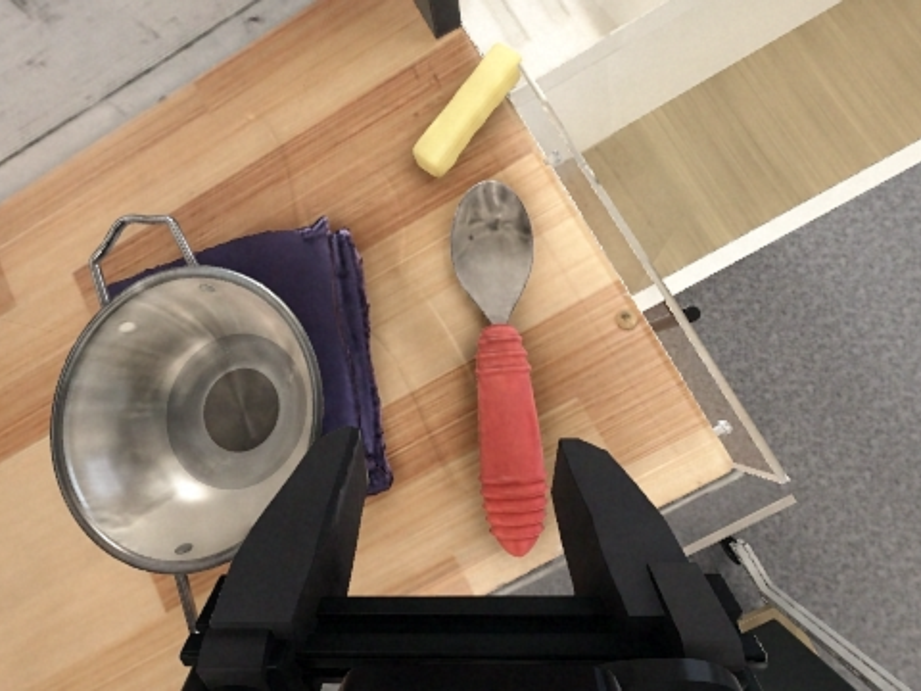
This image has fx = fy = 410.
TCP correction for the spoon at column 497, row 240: Right 14 mm / up 44 mm
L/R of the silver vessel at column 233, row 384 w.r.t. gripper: Left
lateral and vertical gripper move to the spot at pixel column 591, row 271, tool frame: Right 50 mm / up 34 mm
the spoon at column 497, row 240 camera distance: 159 mm
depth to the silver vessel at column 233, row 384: 160 mm
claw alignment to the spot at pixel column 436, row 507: Left 9 mm / down 45 mm
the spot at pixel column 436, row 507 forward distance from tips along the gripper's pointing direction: 24 mm
